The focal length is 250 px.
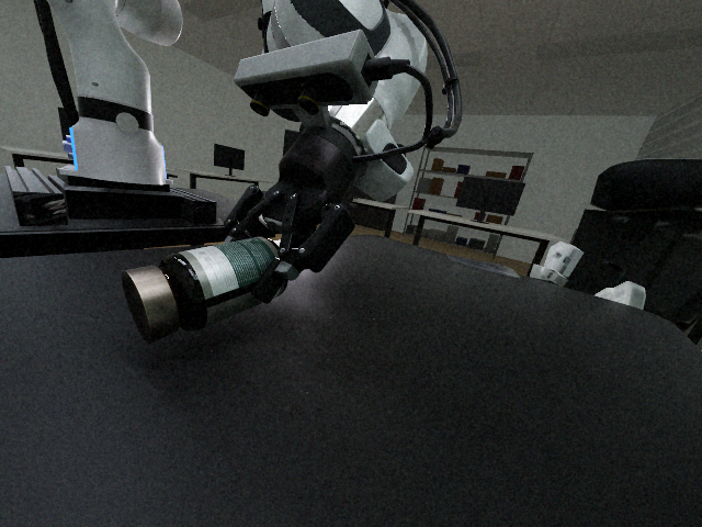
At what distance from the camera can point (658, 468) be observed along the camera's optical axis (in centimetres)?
19.6

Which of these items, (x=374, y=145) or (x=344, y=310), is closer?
(x=374, y=145)

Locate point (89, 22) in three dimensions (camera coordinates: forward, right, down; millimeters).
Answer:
(366, -423, -386)

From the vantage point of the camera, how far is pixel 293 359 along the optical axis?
0.714 feet

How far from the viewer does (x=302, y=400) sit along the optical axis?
0.590 ft

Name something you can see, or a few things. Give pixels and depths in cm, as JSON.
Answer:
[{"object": "supplement bottle", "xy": [203, 291], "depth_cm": 17.0}]

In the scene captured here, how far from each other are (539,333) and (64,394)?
0.50m

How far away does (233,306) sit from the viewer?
193 millimetres

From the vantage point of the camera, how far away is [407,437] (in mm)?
172

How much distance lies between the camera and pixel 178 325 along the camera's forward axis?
16.7 cm

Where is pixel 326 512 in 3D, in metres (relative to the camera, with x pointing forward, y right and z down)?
(0.122, -0.013, 0.122)

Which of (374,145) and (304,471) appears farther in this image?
(374,145)

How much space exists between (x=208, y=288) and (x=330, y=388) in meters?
0.12

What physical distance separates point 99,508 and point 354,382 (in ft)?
0.51

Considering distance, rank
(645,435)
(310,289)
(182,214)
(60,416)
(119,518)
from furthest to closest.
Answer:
1. (182,214)
2. (310,289)
3. (645,435)
4. (60,416)
5. (119,518)

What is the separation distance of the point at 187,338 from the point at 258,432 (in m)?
0.12

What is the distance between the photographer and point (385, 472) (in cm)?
14.7

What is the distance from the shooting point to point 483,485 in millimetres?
154
